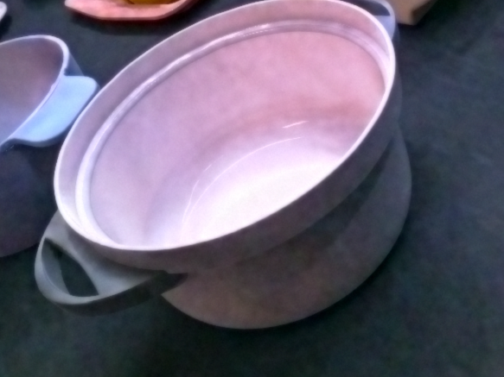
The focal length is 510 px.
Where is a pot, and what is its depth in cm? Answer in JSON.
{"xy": [224, 160], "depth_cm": 23.2}
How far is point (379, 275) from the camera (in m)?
0.173
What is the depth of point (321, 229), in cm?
14.0
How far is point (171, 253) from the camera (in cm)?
12.7
